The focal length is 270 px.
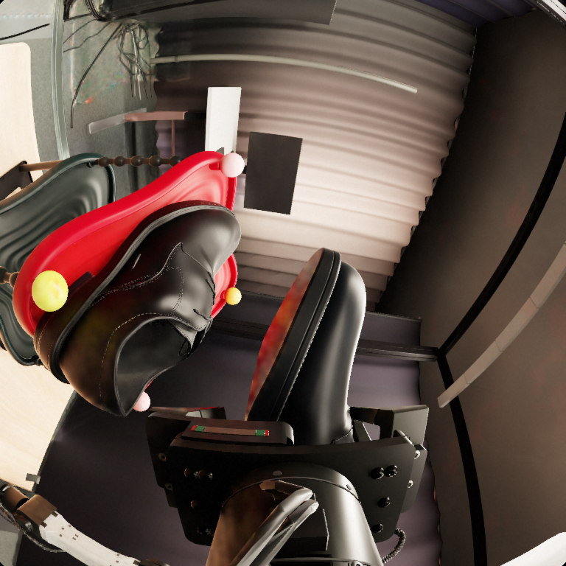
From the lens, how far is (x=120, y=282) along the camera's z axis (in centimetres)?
20.2

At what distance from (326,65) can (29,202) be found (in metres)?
1.82

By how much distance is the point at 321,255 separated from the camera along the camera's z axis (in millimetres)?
149

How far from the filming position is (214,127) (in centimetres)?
122.2

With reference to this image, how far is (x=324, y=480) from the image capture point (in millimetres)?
78

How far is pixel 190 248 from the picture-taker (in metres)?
0.25

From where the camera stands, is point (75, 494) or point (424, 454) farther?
point (75, 494)

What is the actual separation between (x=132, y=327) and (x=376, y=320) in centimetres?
190.7

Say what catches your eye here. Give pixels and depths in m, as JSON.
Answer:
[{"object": "black leather shoe", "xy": [323, 319], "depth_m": 0.137}]

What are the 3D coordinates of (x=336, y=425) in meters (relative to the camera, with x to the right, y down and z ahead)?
(0.032, 0.086, 0.147)

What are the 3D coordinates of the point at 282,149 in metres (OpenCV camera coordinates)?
(-0.002, -0.827, 1.557)

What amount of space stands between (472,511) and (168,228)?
1726 mm

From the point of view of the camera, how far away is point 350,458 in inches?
3.48

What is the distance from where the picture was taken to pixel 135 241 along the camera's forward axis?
0.747ft

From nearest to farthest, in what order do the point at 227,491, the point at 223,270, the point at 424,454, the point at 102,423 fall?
the point at 227,491 → the point at 424,454 → the point at 223,270 → the point at 102,423

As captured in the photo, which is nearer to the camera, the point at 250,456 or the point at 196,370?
the point at 250,456

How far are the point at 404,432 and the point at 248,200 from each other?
1832 mm

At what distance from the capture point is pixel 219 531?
0.06 meters
